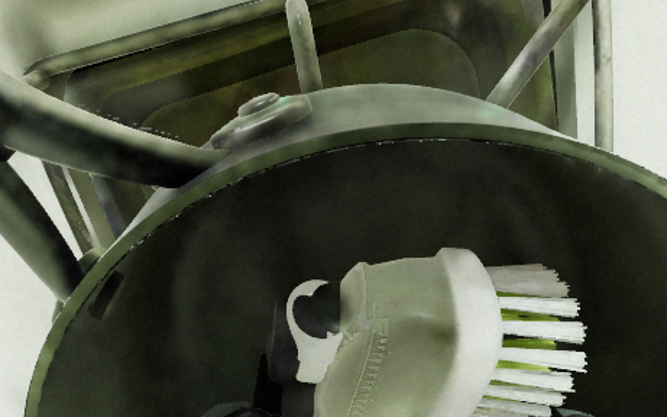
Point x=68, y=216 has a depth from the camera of 209 mm.
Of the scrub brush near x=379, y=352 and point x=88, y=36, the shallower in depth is the scrub brush near x=379, y=352.
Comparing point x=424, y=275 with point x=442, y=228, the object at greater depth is point x=442, y=228.
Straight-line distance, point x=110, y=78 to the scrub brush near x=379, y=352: 155 mm.
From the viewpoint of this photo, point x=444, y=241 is 182 mm away.
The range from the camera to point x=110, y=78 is 200 mm.
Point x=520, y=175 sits 171 mm from the camera.
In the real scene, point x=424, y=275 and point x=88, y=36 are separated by 155 mm, point to point.
